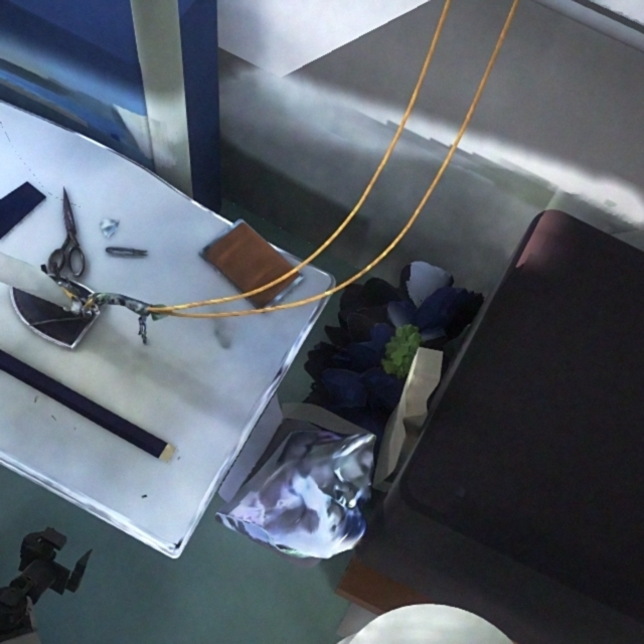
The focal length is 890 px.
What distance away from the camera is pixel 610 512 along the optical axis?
1.947 meters

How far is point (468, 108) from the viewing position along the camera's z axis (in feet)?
7.473

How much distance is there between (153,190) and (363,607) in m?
1.407

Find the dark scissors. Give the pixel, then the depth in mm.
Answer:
[69,232], 2284 mm

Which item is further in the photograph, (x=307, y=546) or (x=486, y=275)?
(x=486, y=275)

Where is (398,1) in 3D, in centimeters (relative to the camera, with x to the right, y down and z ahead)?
(18.1, -75.3, 209.8)

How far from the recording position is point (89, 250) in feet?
7.484

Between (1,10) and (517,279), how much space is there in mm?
1439

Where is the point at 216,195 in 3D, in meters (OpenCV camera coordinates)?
(-0.371, -0.446, 3.154)

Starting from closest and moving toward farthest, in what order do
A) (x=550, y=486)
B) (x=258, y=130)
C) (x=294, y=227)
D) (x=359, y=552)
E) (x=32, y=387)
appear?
(x=550, y=486) < (x=32, y=387) < (x=359, y=552) < (x=258, y=130) < (x=294, y=227)

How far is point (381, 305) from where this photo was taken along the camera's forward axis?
2687 millimetres

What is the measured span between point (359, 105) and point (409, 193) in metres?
0.352

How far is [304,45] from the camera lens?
239.4 cm

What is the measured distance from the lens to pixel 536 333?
210.9 centimetres

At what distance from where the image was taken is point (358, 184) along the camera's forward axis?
9.213 ft

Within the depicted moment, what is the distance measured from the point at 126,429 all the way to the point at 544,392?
975mm

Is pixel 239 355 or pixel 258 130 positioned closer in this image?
pixel 239 355

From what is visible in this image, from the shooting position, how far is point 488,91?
219.3cm

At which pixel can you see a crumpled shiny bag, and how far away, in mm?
(293, 520), 2262 mm
